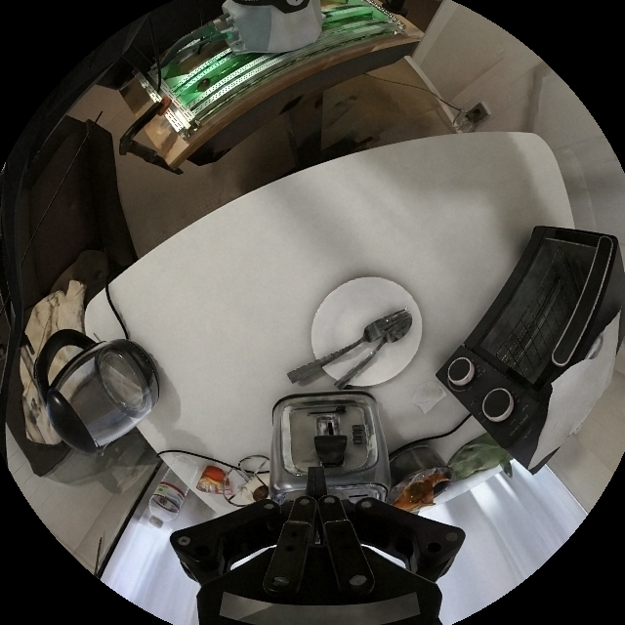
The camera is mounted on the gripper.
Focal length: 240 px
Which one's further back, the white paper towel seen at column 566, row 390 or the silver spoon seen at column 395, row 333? The silver spoon.
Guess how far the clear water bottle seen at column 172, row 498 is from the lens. 12.1 inches.
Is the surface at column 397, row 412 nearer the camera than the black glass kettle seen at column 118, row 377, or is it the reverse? The black glass kettle seen at column 118, row 377.
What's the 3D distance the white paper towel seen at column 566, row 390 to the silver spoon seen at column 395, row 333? 10.5 inches.
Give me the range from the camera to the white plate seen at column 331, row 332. 13.7 inches.
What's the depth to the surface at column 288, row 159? 37.2 inches.
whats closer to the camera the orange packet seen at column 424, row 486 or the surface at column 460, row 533 The surface at column 460, row 533.
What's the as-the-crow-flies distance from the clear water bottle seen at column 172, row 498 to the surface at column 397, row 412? 19.1 inches.
